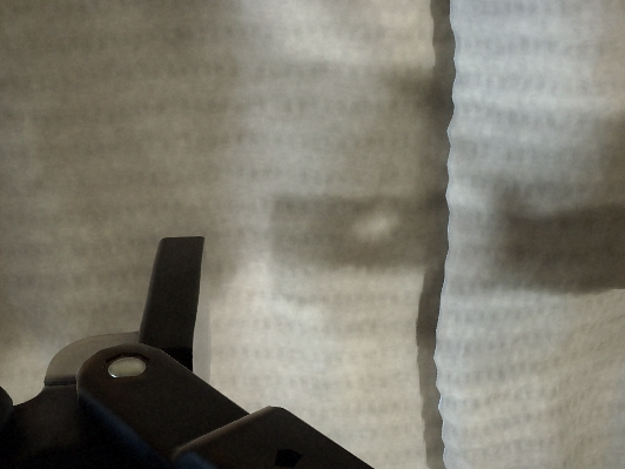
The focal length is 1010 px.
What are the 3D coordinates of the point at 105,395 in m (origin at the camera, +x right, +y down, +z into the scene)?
(-0.023, 0.018, 0.112)

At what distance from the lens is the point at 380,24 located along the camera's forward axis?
16.7cm

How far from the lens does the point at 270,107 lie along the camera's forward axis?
6.89 inches

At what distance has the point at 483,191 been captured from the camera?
0.171 metres

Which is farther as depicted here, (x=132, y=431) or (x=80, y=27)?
(x=80, y=27)

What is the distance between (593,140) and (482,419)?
59 mm

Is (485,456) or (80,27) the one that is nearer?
(80,27)

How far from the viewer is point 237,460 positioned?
0.095 meters

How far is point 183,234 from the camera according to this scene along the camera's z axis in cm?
18.4

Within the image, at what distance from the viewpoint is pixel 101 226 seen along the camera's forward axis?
181mm

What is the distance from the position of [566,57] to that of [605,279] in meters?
0.044

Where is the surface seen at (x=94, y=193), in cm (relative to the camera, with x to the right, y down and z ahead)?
(-3.9, -0.7, 17.8)

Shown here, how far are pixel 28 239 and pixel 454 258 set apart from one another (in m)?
0.077

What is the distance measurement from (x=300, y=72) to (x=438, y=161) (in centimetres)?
3.0

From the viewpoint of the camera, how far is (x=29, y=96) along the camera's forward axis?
168 mm

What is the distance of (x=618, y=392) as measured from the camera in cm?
20.0

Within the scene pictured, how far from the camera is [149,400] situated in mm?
111

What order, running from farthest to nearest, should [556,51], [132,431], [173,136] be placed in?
[173,136] → [556,51] → [132,431]

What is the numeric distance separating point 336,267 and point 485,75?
46 mm

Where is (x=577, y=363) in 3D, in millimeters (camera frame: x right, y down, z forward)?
(50, 24, 190)

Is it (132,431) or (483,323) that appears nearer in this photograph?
(132,431)

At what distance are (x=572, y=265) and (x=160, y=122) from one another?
7.5 centimetres

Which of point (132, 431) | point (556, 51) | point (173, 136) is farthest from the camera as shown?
point (173, 136)
